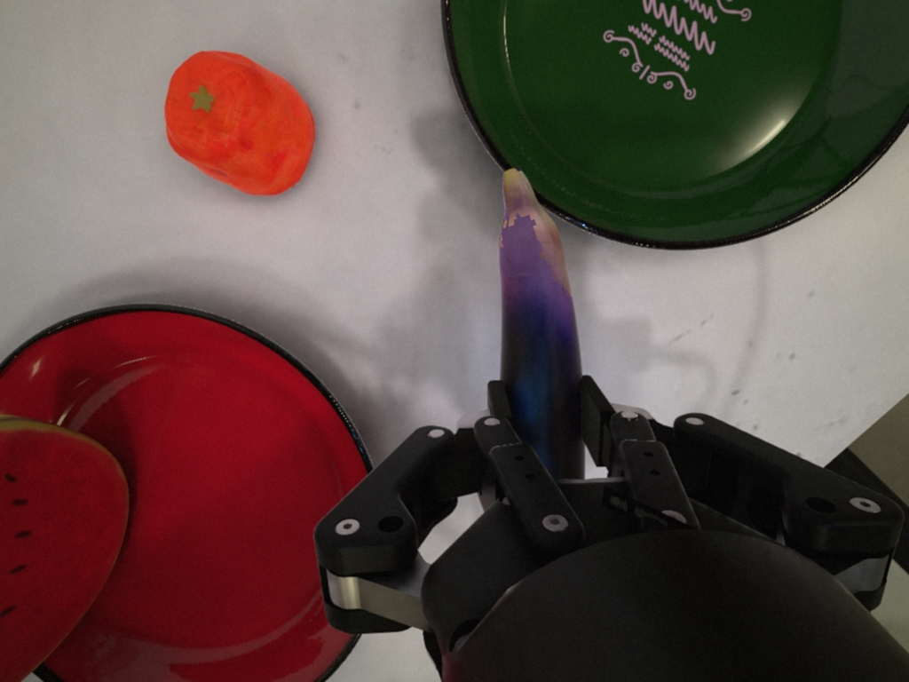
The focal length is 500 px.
| Own-frame vertical fingertip shift toward the orange fruit located at 210,103 | Up |
| fingertips to the orange fruit located at 210,103 along approach axis | 5.5 cm |
| the orange fruit located at 210,103 left-right relation to gripper | Left |
